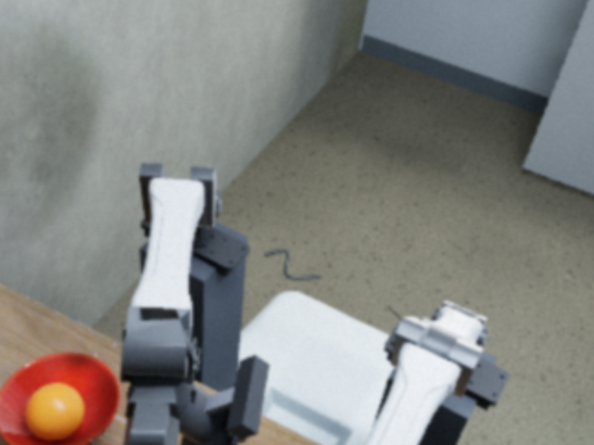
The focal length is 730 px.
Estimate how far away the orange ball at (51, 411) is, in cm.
93.1
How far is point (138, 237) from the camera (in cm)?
227.9
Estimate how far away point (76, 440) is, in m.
1.021
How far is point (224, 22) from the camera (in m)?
2.248
